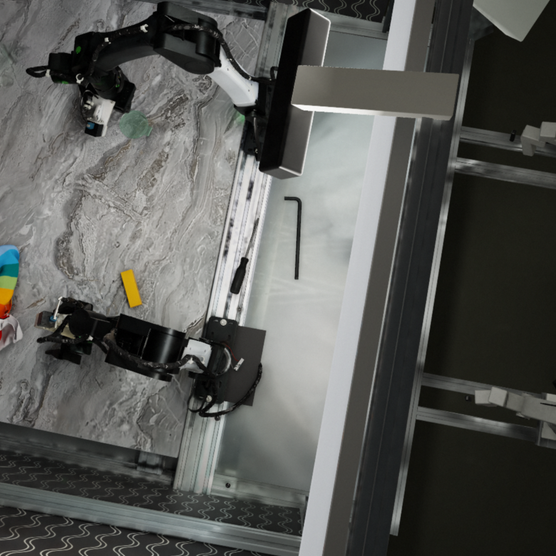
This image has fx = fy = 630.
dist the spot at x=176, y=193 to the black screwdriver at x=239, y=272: 0.26 m.
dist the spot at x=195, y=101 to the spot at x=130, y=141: 0.19 m.
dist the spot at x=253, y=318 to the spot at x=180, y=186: 0.37 m.
